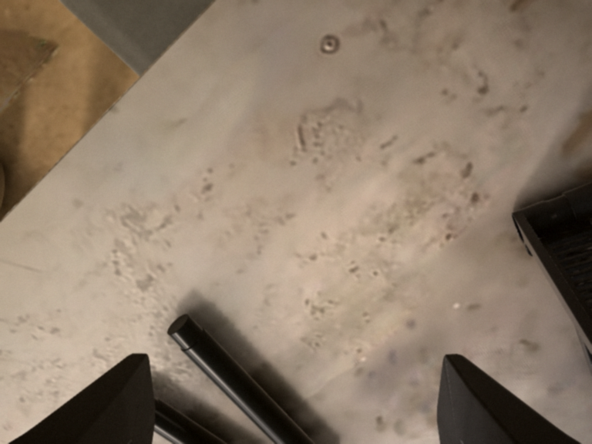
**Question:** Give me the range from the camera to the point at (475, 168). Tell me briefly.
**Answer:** Roughly 0.346m.

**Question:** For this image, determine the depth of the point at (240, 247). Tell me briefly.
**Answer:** About 0.368m.

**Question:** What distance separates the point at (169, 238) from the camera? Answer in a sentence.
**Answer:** It's about 0.366m away.

